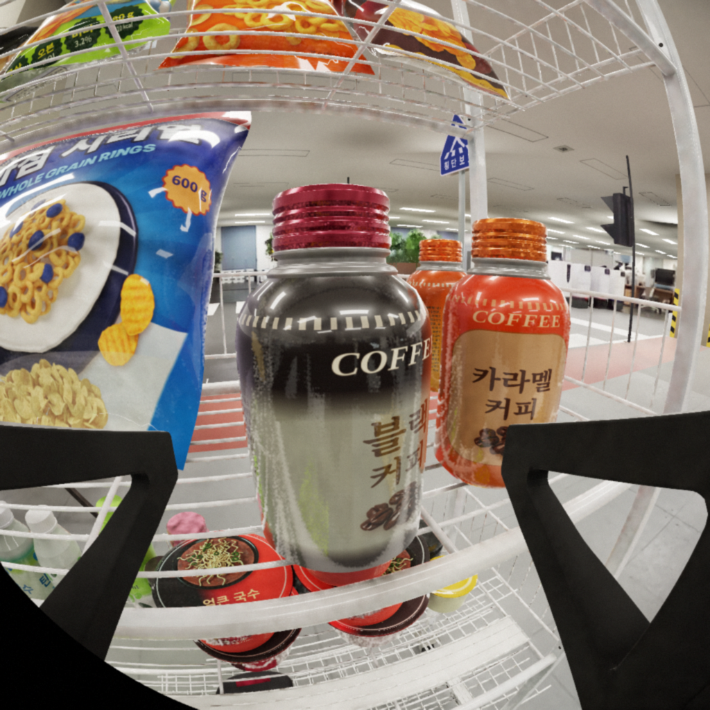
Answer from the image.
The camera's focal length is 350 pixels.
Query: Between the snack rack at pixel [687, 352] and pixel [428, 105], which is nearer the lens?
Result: The snack rack at pixel [687, 352].
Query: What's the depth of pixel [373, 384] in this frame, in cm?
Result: 9 cm.
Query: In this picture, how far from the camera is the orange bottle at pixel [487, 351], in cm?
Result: 14 cm.
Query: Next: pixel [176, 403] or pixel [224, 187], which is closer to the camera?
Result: Pixel [176, 403].
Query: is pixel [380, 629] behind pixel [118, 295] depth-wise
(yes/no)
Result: Yes.
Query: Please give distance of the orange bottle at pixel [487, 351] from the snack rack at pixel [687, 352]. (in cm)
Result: 16 cm.
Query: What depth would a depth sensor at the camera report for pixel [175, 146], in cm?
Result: 19 cm.
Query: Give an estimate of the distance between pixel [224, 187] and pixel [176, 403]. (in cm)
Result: 16 cm.
